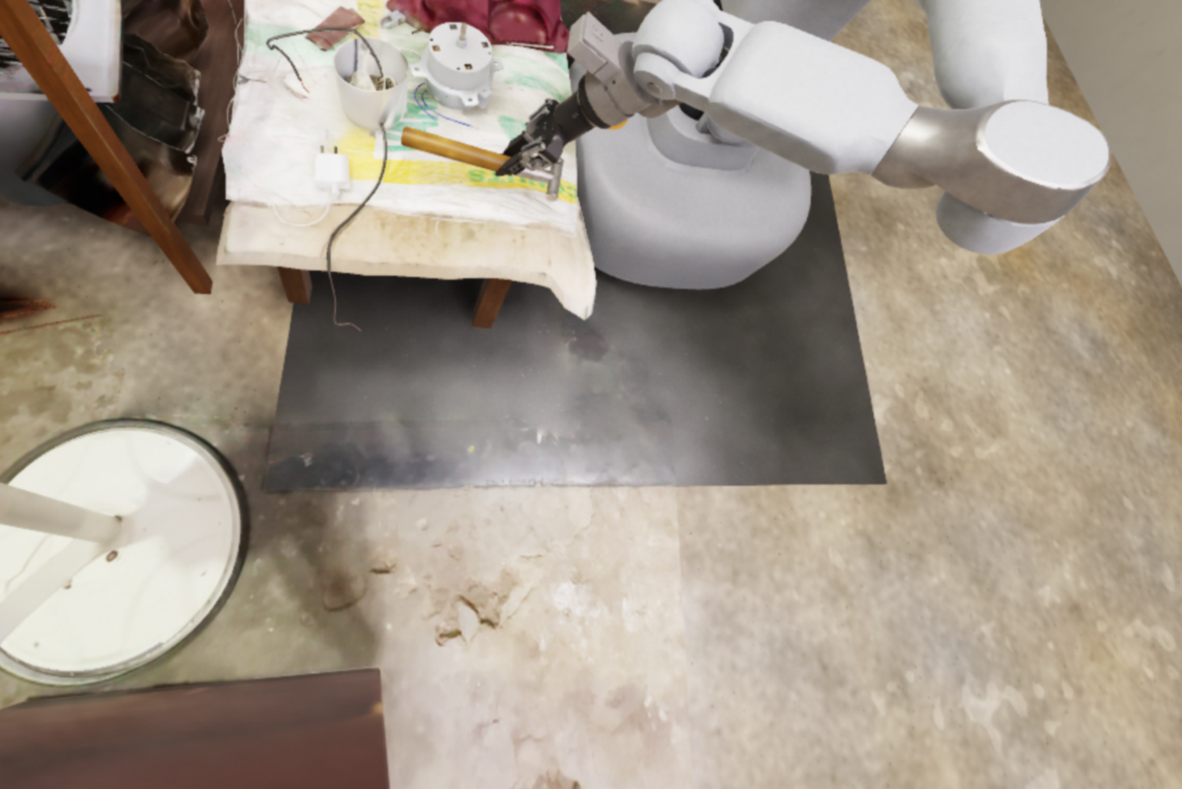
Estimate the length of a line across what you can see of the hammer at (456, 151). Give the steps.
Actual size ≈ 14.7 cm
Edge pixels: (401, 135), (502, 164)
Apparent size = √((502 - 401)² + (164 - 135)²) = 105 px
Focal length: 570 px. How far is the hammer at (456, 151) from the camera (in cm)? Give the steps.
Depth = focal length × actual size / apparent size = 570 × 14.7 / 105 = 79.8 cm
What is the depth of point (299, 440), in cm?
105.5
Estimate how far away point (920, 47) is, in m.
1.934
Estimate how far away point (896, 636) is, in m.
1.183
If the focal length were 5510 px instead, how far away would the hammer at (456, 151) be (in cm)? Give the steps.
Depth = focal length × actual size / apparent size = 5510 × 14.7 / 105 = 771.4 cm
